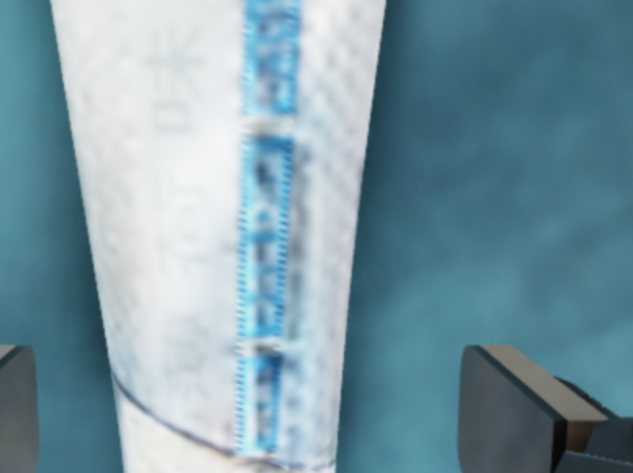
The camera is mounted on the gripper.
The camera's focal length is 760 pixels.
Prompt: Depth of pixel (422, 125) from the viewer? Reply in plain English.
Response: I'd estimate 137mm.

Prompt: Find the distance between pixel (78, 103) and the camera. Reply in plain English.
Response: Close to 116mm.

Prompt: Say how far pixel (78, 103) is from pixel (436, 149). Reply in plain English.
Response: My estimate is 63mm.

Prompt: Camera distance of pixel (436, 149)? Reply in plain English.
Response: I'd estimate 139mm.

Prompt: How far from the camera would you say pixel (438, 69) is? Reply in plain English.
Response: Approximately 134mm.

